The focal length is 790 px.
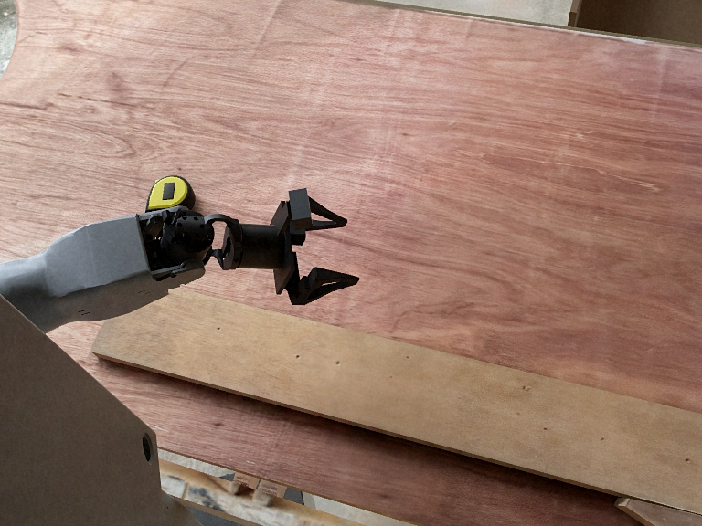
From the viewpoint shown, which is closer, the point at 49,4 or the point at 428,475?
the point at 428,475

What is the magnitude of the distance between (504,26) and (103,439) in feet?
3.309

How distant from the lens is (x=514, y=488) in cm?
98.8

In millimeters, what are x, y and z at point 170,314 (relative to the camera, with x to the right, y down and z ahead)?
(-261, 75, 1141)

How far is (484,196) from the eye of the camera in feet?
3.936

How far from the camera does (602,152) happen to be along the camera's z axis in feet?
3.984

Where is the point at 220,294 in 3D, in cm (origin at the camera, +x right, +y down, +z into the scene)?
(-19.3, 4.7, 116.9)

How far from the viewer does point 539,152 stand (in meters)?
1.228

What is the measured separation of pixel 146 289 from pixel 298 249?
0.303 meters

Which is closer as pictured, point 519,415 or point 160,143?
point 519,415

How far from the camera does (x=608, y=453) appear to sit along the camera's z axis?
38.50 inches

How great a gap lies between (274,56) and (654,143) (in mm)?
652

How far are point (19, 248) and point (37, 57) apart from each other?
41.3 centimetres

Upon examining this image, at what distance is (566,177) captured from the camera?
47.25 inches

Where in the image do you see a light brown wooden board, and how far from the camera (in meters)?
[288, 369], 1.079 meters

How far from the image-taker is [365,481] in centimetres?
101.2

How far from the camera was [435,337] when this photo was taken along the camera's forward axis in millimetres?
1098

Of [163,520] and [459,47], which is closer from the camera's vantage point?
[163,520]
